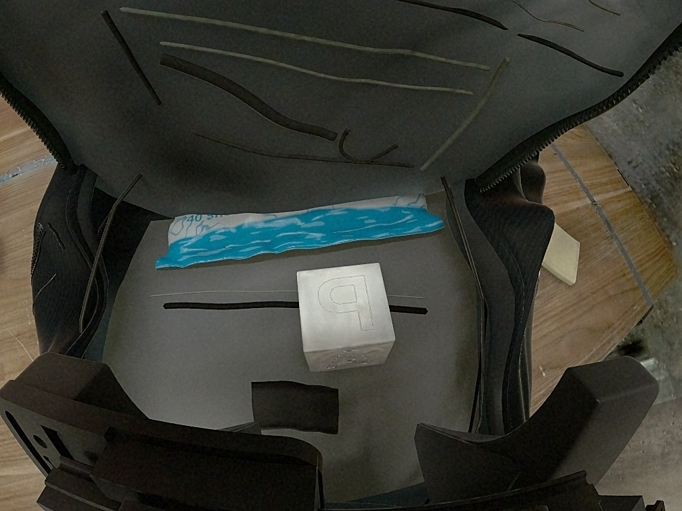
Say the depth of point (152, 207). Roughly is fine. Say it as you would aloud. Twenty-five centimetres
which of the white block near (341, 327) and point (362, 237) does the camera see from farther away Point (362, 237)
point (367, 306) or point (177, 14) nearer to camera Point (177, 14)
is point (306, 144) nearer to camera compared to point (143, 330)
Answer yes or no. Yes
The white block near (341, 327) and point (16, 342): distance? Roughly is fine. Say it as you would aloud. Thirty-two centimetres
